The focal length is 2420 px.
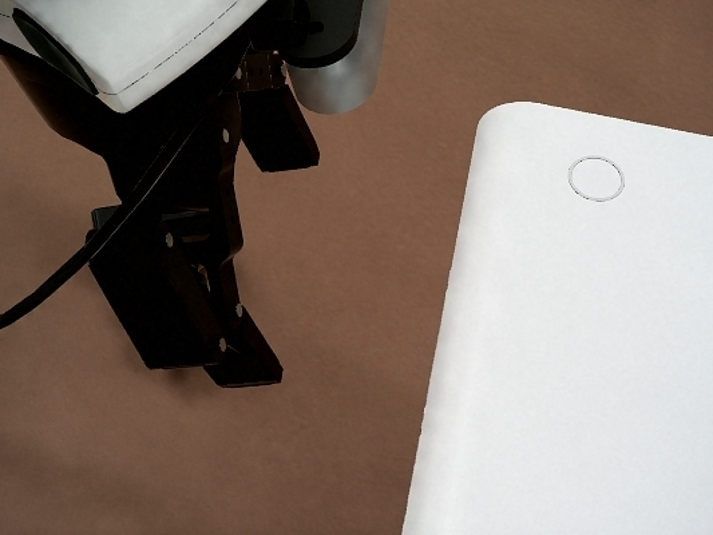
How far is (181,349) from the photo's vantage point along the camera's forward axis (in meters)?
0.766

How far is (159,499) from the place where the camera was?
890 millimetres

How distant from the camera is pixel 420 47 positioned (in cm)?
102.4

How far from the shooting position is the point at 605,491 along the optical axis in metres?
0.558

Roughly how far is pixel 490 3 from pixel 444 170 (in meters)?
0.094

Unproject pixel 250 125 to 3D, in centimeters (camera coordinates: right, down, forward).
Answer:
(-3.8, -5.1, 86.1)

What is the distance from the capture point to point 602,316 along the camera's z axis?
23.08 inches

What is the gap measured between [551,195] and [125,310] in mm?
195

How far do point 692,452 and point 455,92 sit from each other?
0.461 meters

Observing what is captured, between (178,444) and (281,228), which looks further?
(281,228)

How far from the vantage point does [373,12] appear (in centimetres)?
70.4

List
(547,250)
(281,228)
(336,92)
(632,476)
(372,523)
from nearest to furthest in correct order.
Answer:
(632,476)
(547,250)
(336,92)
(372,523)
(281,228)

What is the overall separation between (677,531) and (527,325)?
2.52 inches

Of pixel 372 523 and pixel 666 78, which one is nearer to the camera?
pixel 372 523

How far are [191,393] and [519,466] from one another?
1.217 feet

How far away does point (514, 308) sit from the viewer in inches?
23.06

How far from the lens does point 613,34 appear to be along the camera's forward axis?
40.68 inches

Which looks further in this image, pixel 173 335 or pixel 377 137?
pixel 377 137

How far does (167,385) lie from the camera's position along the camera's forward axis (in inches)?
36.17

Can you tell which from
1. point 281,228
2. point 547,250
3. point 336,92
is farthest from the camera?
point 281,228

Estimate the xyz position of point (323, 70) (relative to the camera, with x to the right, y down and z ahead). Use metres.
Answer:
(-0.010, -0.056, 0.689)

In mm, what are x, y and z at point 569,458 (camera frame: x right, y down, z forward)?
(49, 44, 562)

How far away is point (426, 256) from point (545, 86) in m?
0.104
